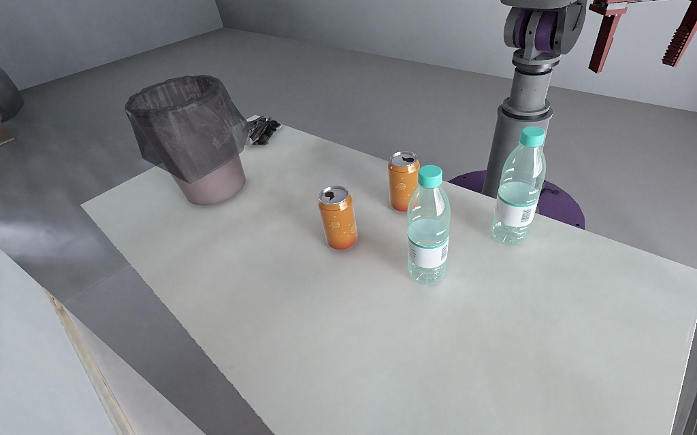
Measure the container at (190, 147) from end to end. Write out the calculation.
Physical size ≈ 22.0 cm
Endpoints: (140, 152), (230, 98)
Apparent size = √((230 - 140)² + (152 - 98)²) = 105 px
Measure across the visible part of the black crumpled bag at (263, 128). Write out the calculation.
Physical size ≈ 8.8 cm
Endpoints: (262, 145), (264, 117)
Apparent size = √((264 - 262)² + (145 - 117)²) = 28 px
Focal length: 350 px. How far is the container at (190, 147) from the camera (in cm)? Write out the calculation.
Distance = focal length · physical size / apparent size = 350 · 22.0 / 105 = 73.3 cm
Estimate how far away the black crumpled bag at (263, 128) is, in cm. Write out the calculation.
Distance = focal length · physical size / apparent size = 350 · 8.8 / 28 = 110.0 cm
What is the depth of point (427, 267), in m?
0.570
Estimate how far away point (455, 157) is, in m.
2.269
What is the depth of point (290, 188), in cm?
87.9
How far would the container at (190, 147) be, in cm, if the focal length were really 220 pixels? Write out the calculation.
Distance = focal length · physical size / apparent size = 220 · 22.0 / 105 = 46.1 cm
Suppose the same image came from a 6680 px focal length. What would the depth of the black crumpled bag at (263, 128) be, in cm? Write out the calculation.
Distance = focal length · physical size / apparent size = 6680 · 8.8 / 28 = 2099.4 cm
